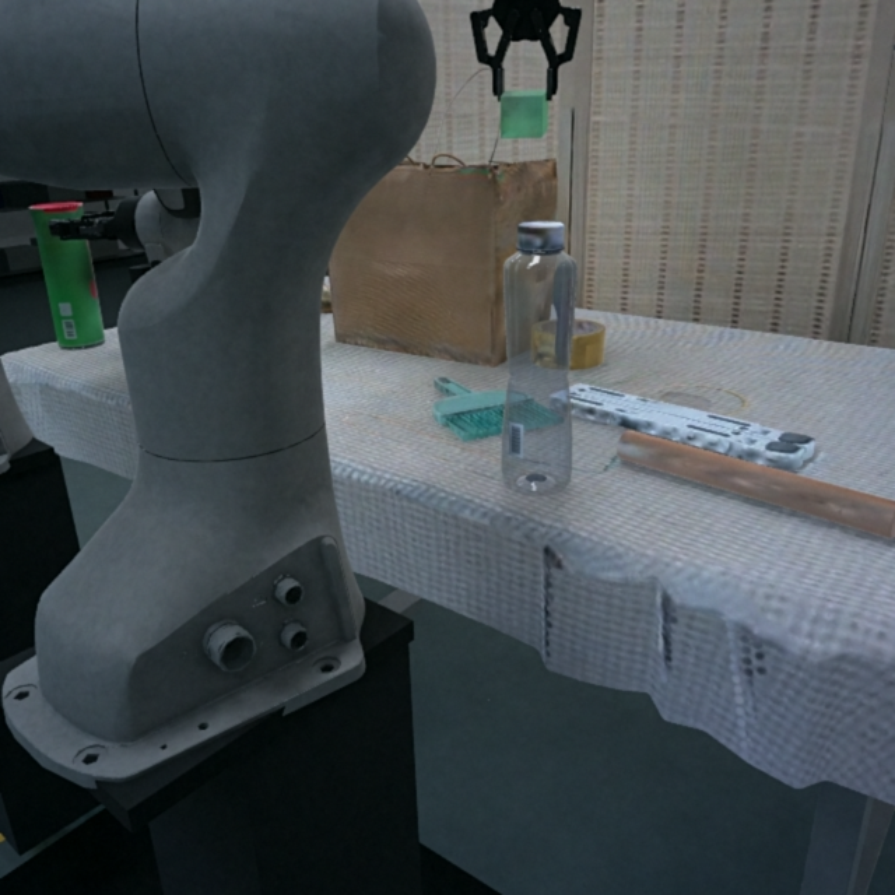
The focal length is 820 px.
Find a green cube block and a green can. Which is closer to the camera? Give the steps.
Green cube block: at (515, 113), depth ≈ 103.1 cm
Green can: at (55, 253), depth ≈ 119.0 cm
Compare the depths: 103.1 < 119.0
Closer to the camera: green cube block
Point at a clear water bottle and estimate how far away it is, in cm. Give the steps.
Location: (539, 455)
Edge pixels: (537, 496), (540, 250)
Apparent size = √((540 − 537)² + (496 − 250)²) = 246 px
Actual size ≈ 21.3 cm
Distance = focal length × actual size / apparent size = 820 × 21.3 / 246 = 71.0 cm
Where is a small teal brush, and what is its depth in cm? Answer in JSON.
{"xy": [487, 411], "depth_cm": 92.3}
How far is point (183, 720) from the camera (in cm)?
44.5
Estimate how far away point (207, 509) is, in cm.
44.8
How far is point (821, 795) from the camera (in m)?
0.97
